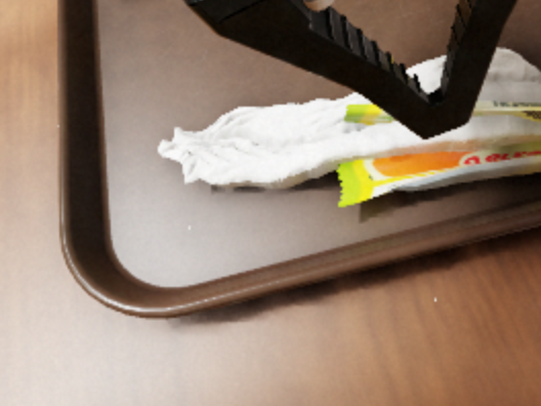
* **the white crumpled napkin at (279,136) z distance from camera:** 216 mm
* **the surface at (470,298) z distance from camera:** 184 mm
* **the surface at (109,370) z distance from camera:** 197 mm
